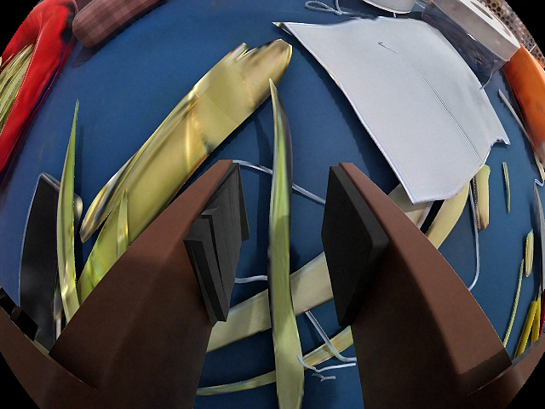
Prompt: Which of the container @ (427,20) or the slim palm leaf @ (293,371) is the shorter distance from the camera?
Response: the slim palm leaf

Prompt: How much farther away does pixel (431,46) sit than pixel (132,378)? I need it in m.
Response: around 0.097 m

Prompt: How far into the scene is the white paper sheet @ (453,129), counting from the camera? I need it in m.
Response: around 0.096 m

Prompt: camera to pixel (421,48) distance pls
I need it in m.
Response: around 0.112 m

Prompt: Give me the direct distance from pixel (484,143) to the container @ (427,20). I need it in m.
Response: around 0.160 m

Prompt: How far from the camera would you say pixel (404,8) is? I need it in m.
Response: around 0.122 m

